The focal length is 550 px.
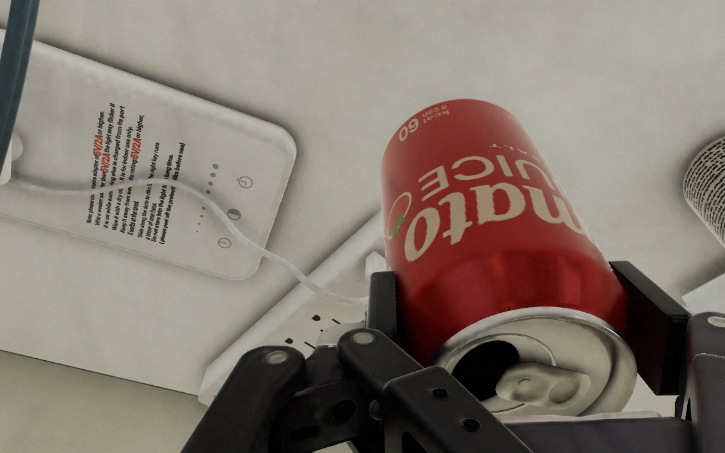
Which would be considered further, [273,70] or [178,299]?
[178,299]

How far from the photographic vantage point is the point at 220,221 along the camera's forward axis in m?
0.326

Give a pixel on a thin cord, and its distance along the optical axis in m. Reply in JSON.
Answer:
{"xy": [111, 187], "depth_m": 0.310}

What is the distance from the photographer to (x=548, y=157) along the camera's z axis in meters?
0.315

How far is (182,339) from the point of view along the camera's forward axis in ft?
1.344

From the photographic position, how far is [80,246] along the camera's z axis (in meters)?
0.361

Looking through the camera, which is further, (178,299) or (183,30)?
(178,299)

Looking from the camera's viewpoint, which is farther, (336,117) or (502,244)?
(336,117)

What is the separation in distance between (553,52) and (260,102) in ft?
0.517

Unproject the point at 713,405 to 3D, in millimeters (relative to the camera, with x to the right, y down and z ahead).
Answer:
(56, 28, 86)

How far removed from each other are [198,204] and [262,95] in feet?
0.241

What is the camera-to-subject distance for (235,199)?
1.037ft

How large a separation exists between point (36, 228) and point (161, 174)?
0.109 m

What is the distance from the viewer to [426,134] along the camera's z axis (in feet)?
0.641

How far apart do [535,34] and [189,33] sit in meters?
0.175

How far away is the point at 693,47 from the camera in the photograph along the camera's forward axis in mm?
276

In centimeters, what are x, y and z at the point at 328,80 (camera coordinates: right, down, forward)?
(-1.8, -7.7, 29.2)

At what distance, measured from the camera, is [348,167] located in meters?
0.322
